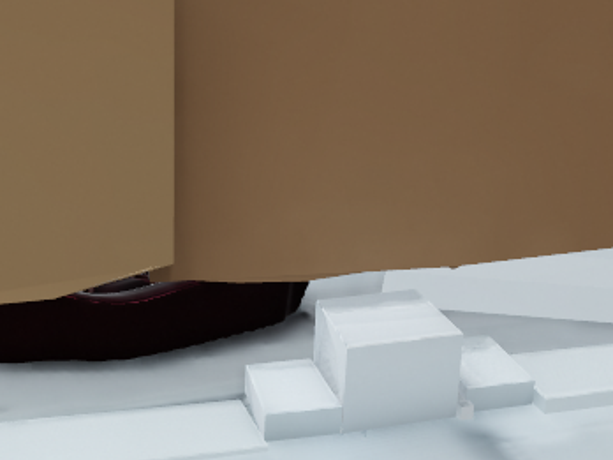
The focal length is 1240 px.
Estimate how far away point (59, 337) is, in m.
0.63
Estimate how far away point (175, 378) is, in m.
0.62
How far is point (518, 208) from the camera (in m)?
0.60
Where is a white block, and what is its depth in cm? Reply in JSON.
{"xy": [411, 344], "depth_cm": 56.5}
